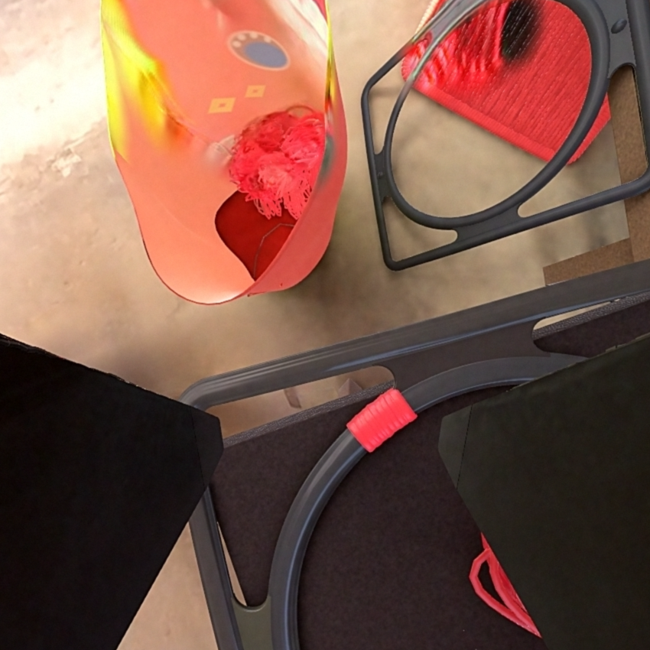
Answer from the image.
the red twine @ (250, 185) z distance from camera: 421 mm
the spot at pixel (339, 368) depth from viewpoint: 153 mm
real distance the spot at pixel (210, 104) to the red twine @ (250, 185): 95 mm
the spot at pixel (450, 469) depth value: 77 mm
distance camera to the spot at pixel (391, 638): 151 mm
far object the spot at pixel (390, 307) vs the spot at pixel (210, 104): The spot at pixel (390, 307)
